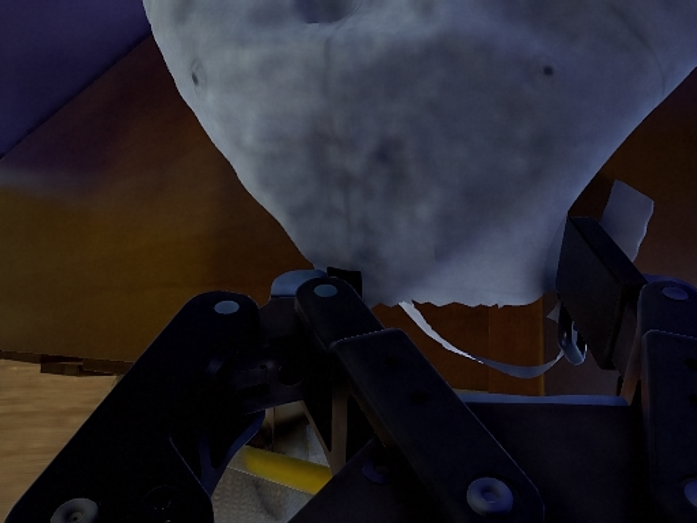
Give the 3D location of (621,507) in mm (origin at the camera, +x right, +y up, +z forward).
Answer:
(34, -31, 80)

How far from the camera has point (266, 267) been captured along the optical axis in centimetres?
51.3

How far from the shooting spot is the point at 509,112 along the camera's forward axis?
0.12 metres

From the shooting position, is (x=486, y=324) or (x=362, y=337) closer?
(x=362, y=337)

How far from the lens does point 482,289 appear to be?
0.463ft

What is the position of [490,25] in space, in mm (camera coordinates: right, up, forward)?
(26, 44, 119)

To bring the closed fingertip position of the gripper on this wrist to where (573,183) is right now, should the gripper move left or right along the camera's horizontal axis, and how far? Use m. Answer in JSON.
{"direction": "right", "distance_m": 0.019}

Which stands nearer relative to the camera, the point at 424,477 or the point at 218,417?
the point at 424,477

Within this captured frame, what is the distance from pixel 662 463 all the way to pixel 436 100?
7.1 cm

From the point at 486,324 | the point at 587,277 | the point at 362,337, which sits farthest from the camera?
the point at 486,324

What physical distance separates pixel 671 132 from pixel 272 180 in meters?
0.40

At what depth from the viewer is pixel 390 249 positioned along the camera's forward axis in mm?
131

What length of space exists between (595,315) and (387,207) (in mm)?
55

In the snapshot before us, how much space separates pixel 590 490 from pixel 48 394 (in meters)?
1.67

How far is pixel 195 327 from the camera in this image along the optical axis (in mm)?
110

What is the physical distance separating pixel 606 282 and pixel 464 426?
0.229 ft

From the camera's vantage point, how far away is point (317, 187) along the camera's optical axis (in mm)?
132

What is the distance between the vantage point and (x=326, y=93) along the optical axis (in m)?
0.12

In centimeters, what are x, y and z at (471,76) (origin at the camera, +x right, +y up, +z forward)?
(2.3, 3.4, 11.8)

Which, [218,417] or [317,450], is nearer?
[218,417]

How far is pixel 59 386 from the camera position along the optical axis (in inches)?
61.56

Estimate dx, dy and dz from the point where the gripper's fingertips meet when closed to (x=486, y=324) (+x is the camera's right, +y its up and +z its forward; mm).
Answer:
(46, -39, 174)

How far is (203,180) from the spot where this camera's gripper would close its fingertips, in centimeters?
47.7

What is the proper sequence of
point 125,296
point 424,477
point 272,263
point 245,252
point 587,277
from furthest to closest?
point 125,296 > point 245,252 > point 272,263 > point 587,277 > point 424,477

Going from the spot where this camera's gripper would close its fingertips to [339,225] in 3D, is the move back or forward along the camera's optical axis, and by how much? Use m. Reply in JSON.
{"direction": "back", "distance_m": 0.039}

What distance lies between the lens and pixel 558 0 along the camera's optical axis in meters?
0.13
